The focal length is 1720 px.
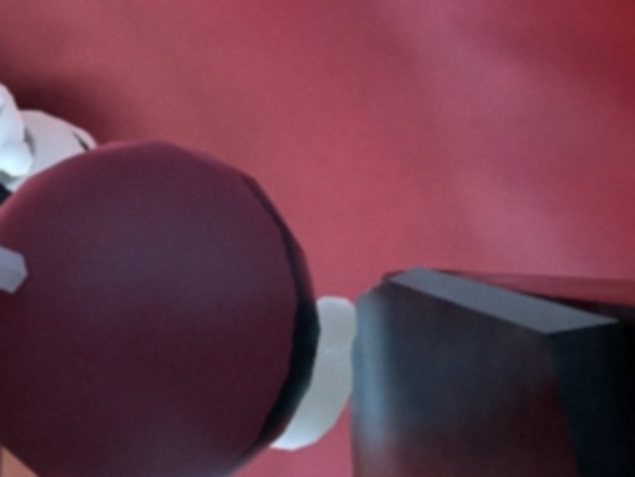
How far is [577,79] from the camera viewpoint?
158 millimetres

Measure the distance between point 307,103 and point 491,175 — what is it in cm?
2.0

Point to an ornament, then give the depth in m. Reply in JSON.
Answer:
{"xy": [119, 297], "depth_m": 0.090}

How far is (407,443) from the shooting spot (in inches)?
3.24

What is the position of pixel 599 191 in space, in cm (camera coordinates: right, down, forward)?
(2.7, -0.4, 16.5)

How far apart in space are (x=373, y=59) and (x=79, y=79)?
0.099ft

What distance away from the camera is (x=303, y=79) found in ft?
0.573

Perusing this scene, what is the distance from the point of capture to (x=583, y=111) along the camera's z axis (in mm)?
160

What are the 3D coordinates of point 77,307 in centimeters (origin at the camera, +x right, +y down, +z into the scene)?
(-1.3, 0.4, 9.0)

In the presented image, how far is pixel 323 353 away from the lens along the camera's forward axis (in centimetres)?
10.8

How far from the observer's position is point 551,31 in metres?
0.155

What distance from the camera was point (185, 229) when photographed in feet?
0.300

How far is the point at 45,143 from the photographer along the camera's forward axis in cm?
16.5
